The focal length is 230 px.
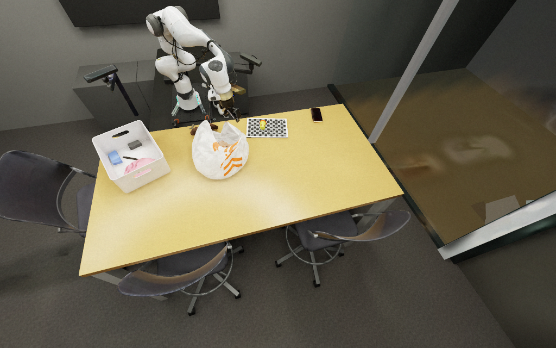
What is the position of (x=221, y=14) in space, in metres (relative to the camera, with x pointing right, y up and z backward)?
(-0.623, 1.765, -2.543)

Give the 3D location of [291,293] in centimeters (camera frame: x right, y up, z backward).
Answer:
(12.0, -103.4, -199.2)

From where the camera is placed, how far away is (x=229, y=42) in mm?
2798

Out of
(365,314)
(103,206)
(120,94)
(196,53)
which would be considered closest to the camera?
(103,206)

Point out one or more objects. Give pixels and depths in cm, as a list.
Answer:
- white basket (151, 151): 152.1 cm
- white plastic bag (214, 162): 133.5 cm
- chair (336, 232): 157.5 cm

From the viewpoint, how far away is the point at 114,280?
124.9 centimetres

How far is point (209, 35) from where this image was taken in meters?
2.673

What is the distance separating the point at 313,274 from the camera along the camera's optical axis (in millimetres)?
2089

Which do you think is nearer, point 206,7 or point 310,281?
point 310,281

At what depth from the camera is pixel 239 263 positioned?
2.109m

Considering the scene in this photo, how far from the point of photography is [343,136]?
1.716 metres

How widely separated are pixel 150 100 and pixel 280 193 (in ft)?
7.145

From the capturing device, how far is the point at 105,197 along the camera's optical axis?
1313mm

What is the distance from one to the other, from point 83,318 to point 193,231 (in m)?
1.475

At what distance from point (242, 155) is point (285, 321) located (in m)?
1.418

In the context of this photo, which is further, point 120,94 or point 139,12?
point 120,94

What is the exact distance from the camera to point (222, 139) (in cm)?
157.9

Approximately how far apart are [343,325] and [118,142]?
7.096 ft
